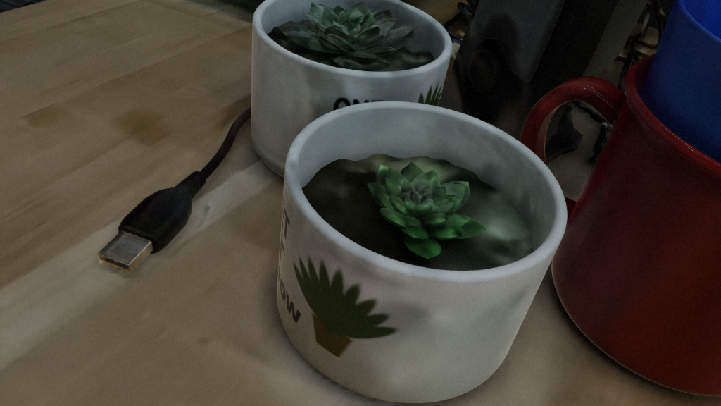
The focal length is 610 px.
The vector from the white pot @ (412, 278) to the black cable @ (146, 228) has a length of 0.11 metres.
When the black cable @ (146, 228) and the white pot @ (412, 278) are compared by distance to the camera, the closer is the white pot.
The estimated depth of the point at (631, 20) from the camera is 0.26 metres.
Looking at the point at (579, 187) and the point at (641, 129), what sits nearer the lens is the point at (641, 129).
distance from the point at (641, 129) to the point at (335, 278) is roughly 0.10 metres
